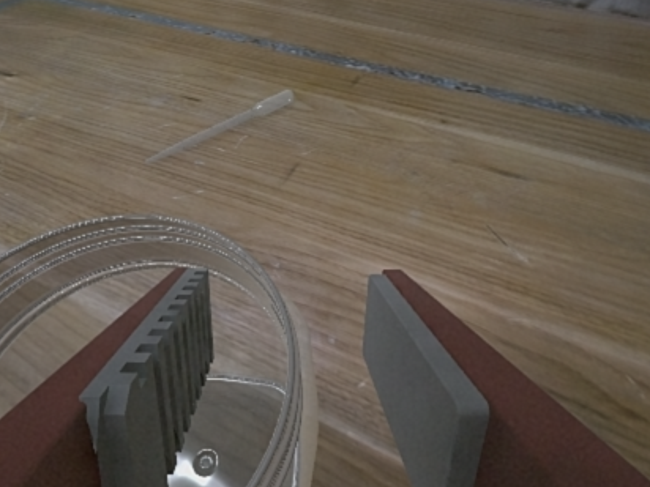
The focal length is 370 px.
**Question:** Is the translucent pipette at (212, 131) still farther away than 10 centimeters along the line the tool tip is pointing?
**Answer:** yes

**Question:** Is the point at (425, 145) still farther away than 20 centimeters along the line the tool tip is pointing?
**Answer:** yes

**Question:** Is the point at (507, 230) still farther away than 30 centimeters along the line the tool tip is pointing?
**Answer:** no

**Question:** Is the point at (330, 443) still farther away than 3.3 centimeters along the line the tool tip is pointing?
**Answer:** yes

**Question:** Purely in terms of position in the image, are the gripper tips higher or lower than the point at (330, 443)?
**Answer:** higher

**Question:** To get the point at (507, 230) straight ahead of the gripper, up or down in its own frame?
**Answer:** down

